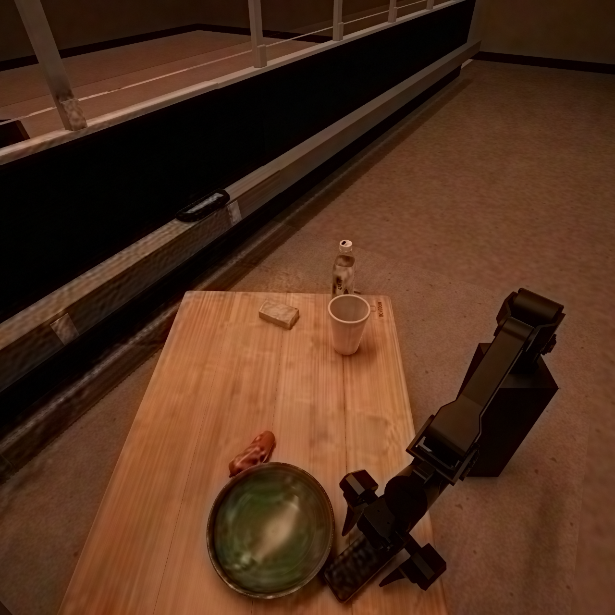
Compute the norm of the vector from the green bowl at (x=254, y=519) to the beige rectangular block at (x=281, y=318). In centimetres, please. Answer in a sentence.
From the green bowl at (x=254, y=519) to the beige rectangular block at (x=281, y=318) it is 49.1 centimetres.
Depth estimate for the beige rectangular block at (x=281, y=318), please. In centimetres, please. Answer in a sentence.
The camera sees the beige rectangular block at (x=281, y=318) at a depth of 105.9 centimetres.
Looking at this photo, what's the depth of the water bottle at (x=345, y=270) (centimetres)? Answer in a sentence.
From the lens, the water bottle at (x=345, y=270) is about 100.6 centimetres away.
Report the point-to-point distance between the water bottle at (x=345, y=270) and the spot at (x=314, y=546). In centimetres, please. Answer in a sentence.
A string stretched from the water bottle at (x=345, y=270) to the spot at (x=314, y=546) would measure 59.9 centimetres.
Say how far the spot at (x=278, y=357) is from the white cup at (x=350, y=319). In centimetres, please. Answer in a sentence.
The vector from the spot at (x=278, y=357) to the white cup at (x=350, y=319) has a length of 20.1 centimetres.
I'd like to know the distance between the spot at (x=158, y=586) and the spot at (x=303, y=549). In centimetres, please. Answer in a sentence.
distance from the spot at (x=158, y=586) to the spot at (x=303, y=549) is roughly 23.6 centimetres
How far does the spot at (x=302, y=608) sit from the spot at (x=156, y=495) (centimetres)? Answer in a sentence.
The segment joining the spot at (x=156, y=495) and the spot at (x=302, y=608) has a length of 32.2 centimetres.
